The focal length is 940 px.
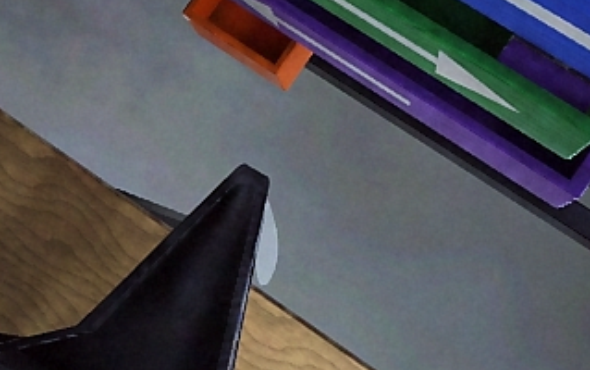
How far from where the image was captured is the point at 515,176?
0.29 m

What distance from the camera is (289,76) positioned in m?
0.36

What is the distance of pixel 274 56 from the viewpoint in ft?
1.21

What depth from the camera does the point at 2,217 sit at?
1.312 ft

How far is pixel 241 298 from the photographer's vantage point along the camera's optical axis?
9.48 inches

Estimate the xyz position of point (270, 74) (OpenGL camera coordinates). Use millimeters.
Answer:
(-9, 41, -350)

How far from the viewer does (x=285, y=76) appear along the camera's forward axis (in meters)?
0.35

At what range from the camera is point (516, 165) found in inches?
10.60

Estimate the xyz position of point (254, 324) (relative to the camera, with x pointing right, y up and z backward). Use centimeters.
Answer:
(-1.7, -5.7, -38.4)

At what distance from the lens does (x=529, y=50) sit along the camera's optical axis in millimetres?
265

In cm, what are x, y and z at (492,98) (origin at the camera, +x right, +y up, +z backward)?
(4.4, 1.9, -21.9)

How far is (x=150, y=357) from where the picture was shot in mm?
241
